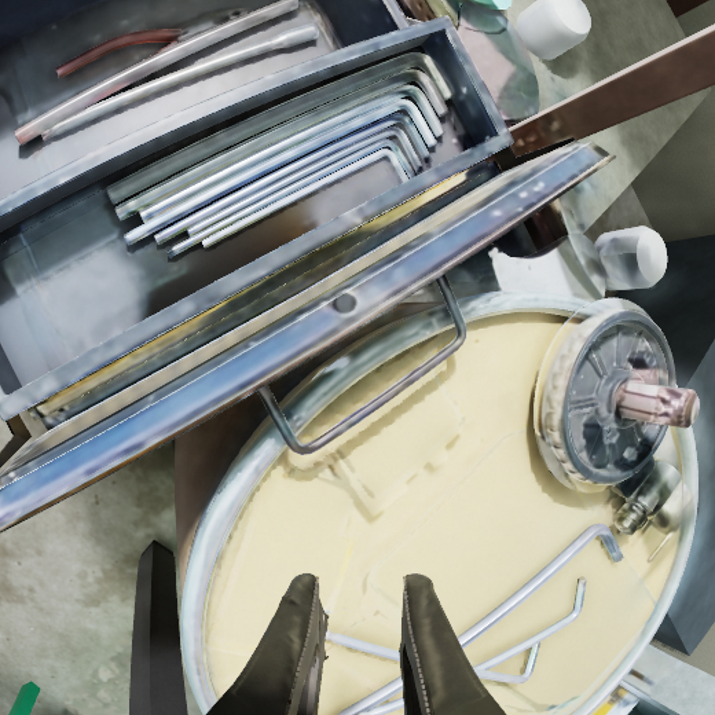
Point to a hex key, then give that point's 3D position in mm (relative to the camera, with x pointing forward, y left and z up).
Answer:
(169, 183), at (273, 112, 98)

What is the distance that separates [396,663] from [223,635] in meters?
0.110

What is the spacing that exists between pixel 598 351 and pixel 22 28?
1.667 feet

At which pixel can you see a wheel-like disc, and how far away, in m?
(624, 369), 0.298 m

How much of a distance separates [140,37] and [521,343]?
0.384 meters

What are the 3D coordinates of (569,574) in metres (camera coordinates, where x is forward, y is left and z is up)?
(0.331, -0.149, -0.165)

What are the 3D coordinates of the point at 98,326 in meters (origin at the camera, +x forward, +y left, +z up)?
(0.276, 0.153, 0.012)

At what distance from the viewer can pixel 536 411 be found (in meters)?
0.283

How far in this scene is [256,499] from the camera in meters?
0.250

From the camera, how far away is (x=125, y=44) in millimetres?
340

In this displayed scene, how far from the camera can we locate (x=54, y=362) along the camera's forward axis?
0.269m

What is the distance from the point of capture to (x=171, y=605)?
638 millimetres

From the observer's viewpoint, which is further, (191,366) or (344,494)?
(344,494)

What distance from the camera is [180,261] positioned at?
0.948 ft

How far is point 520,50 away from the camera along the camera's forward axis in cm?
49.5

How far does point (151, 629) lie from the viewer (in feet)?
1.795

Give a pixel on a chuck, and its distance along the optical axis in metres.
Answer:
(638, 510), 0.318 metres

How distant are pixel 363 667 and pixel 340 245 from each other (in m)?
0.266

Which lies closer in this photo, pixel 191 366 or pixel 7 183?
pixel 191 366

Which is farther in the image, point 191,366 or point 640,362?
point 640,362
